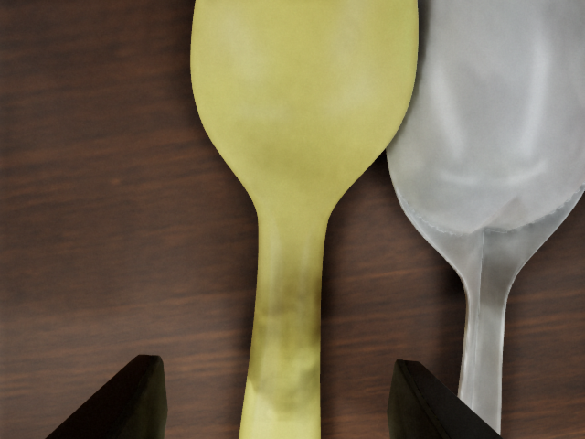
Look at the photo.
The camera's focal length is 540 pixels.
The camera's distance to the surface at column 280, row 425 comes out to 11 centimetres.
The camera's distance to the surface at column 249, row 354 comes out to 12 centimetres.
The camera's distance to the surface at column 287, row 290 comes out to 10 centimetres.
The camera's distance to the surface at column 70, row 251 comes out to 10 centimetres.
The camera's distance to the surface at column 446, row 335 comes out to 11 centimetres.
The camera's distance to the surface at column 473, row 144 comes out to 8 centimetres.
